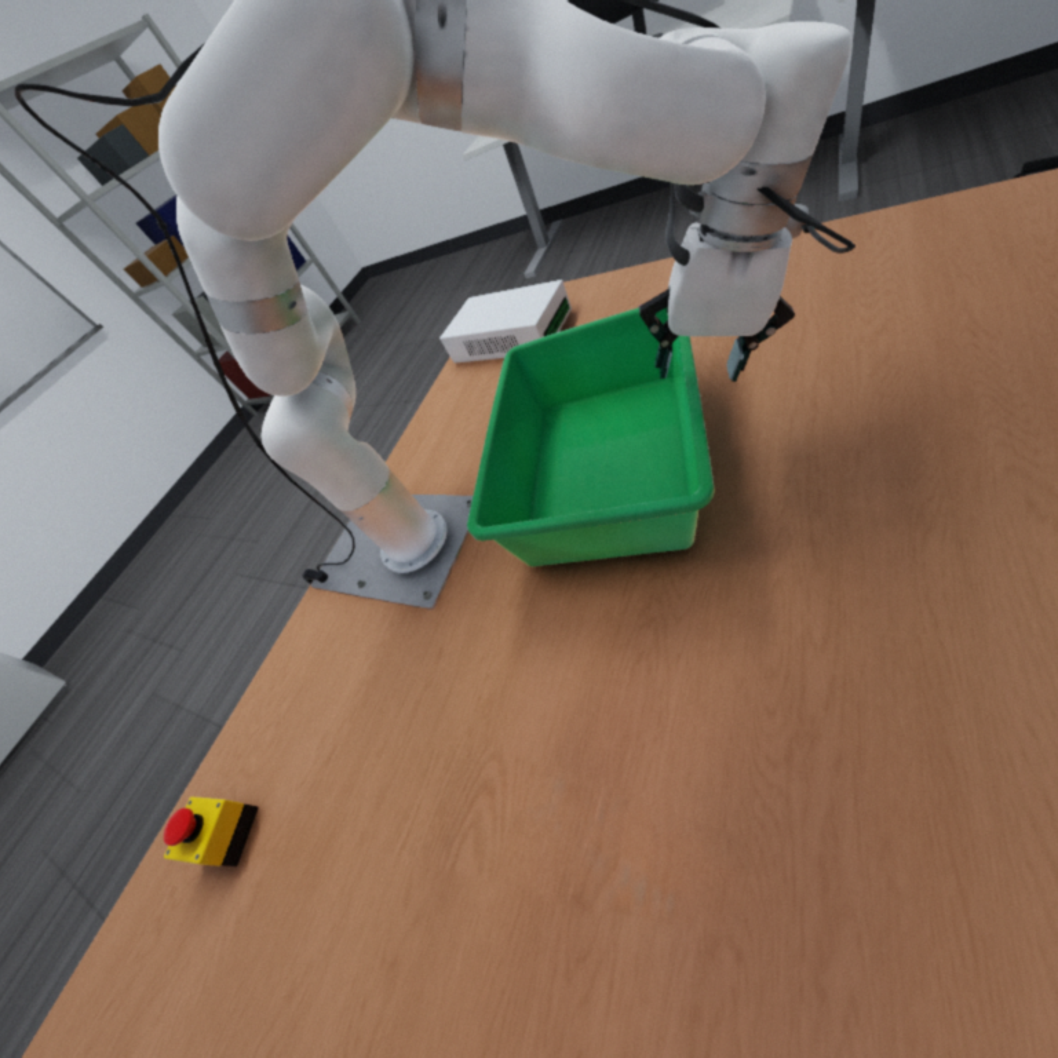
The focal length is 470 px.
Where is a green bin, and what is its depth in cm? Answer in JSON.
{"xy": [586, 396], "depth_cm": 86.0}
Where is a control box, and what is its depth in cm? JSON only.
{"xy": [539, 303], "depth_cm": 100.4}
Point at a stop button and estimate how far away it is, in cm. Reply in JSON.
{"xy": [214, 830], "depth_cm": 58.1}
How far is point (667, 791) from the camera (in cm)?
46.7
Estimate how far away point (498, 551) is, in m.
0.741
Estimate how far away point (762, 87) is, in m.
0.323
